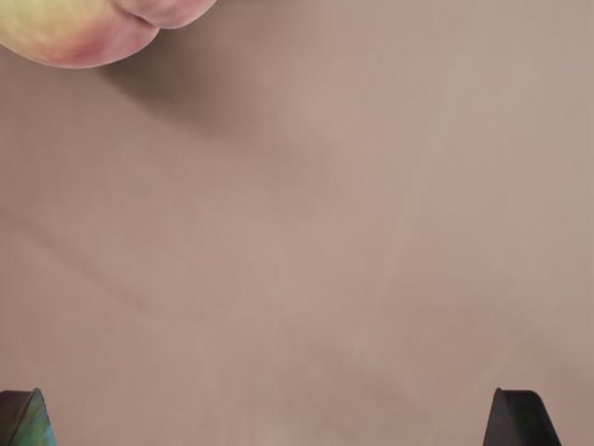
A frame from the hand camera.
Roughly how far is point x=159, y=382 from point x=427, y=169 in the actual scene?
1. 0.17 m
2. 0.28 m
1.
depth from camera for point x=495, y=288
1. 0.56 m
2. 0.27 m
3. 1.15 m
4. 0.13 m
2.
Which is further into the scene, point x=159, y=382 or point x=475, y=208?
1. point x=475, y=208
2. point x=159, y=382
2.
